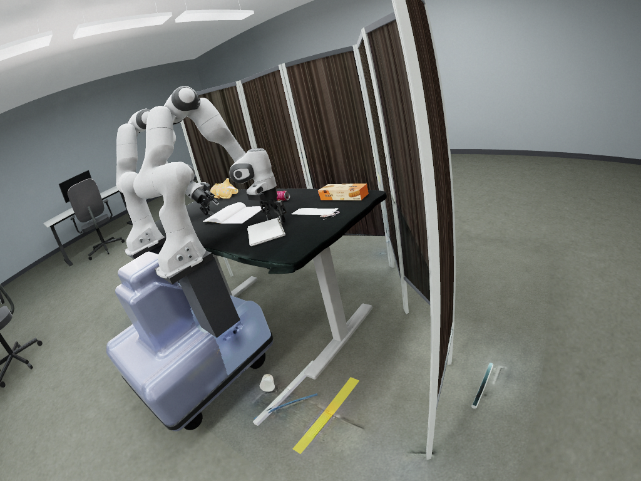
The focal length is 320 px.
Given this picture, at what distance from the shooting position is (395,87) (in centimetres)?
113.1

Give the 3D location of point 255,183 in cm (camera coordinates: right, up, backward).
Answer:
(-27.7, 24.0, -134.1)

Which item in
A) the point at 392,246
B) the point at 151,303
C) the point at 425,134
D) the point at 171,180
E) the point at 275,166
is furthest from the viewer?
the point at 275,166

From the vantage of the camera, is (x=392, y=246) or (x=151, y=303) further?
(x=392, y=246)

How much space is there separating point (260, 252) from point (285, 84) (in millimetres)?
1293

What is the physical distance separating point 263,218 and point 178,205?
0.479 m

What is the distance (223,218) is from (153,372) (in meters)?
0.832

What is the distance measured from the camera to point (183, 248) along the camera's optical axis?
1153 millimetres

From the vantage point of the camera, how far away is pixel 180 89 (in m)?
1.063

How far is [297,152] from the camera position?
7.099 ft

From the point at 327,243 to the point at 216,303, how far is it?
53.5 centimetres

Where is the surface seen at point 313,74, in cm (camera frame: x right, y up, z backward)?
(-4.5, 102.7, -183.4)

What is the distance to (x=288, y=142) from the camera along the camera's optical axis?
85.73 inches

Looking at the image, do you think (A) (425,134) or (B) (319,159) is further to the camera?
(B) (319,159)

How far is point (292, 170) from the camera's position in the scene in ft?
7.498

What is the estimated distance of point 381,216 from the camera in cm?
212.3

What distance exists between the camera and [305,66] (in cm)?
182.2
